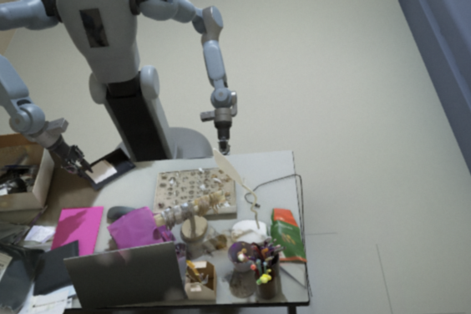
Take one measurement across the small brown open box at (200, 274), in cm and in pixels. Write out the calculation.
Physical size ≈ 12.1 cm
Opposite edges: (200, 260), (200, 299)
Size in the image = 299 - 260 = 39 px
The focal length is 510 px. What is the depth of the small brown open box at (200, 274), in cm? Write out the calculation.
Distance = focal length × physical size / size in the image = 510 × 12.1 / 39 = 158.2 cm
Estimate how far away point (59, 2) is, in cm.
178.7
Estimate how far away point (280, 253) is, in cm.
161.0
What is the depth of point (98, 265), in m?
1.464
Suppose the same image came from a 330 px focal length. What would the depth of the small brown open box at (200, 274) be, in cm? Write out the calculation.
Distance = focal length × physical size / size in the image = 330 × 12.1 / 39 = 102.4 cm
